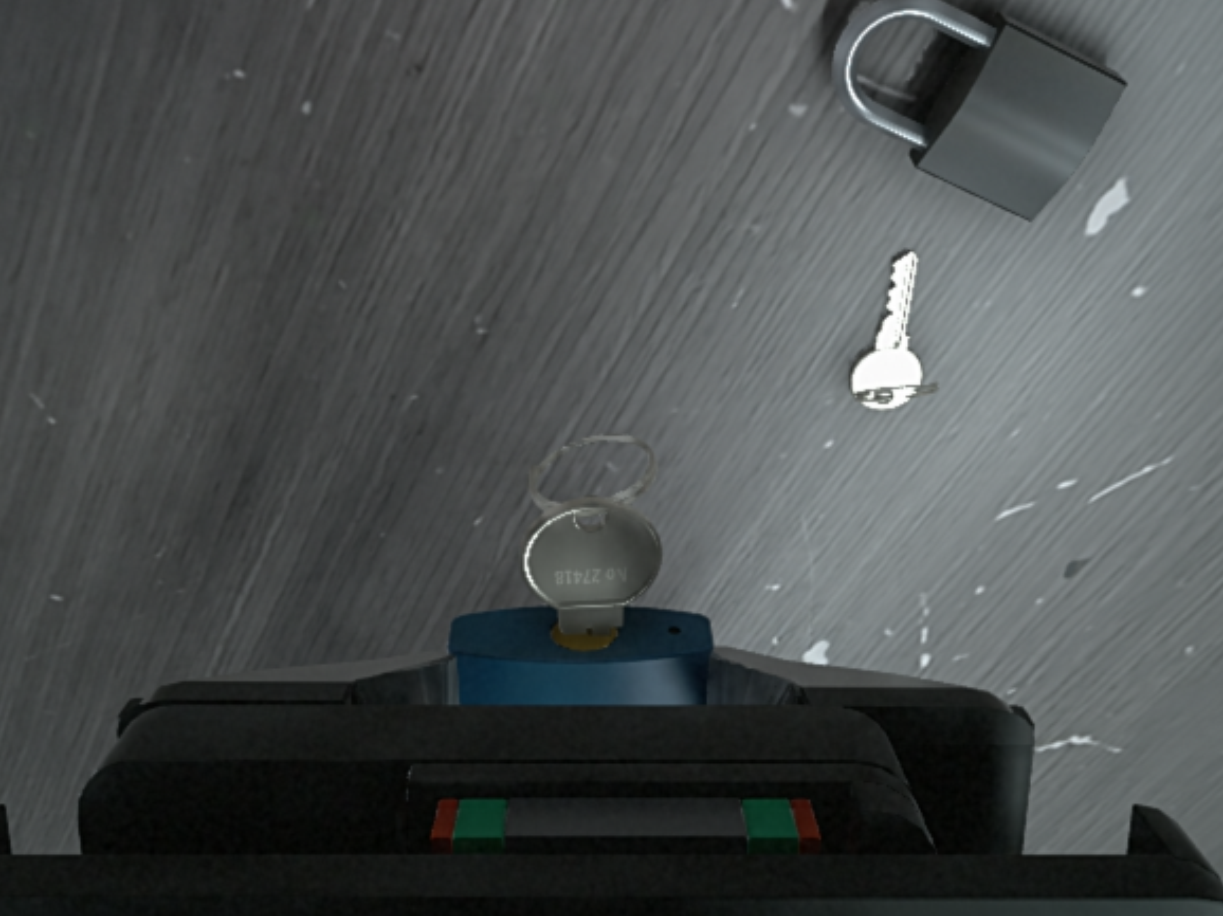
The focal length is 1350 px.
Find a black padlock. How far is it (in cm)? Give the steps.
Location: (1010, 144)
Opposite edges: (842, 32), (1086, 154)
Span in the image = sqrt((1086 - 842)^2 + (154 - 32)^2) = 273 px
Physical span: about 5.4 cm
Distance = focal length * physical span / span in the image = 1350 * 5.4 / 273 = 26.7 cm
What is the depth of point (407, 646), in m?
0.356
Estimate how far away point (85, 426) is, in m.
0.316
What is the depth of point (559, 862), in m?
0.101
